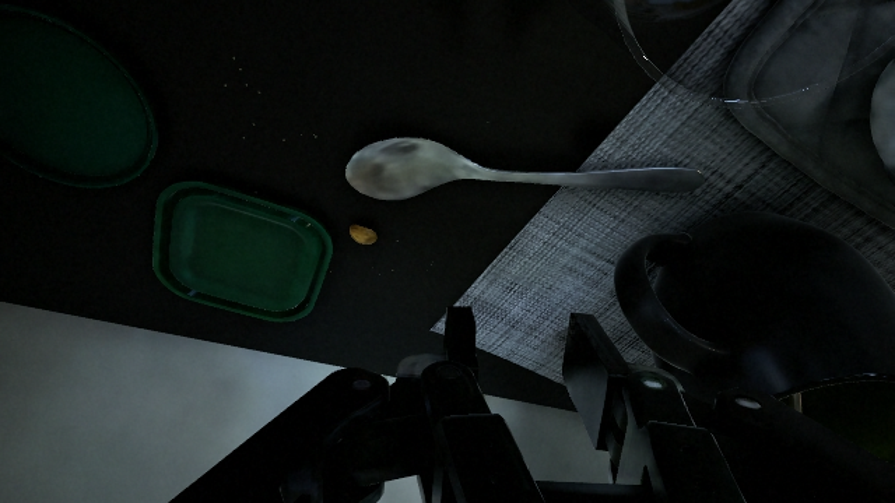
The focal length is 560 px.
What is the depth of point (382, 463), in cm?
11.8
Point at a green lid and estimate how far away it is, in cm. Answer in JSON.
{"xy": [66, 98], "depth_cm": 24.9}
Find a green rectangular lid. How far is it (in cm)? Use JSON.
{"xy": [281, 281], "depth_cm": 32.3}
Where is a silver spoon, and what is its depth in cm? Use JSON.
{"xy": [383, 159], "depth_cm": 26.3}
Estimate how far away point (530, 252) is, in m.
0.31
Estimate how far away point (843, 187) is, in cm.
26.5
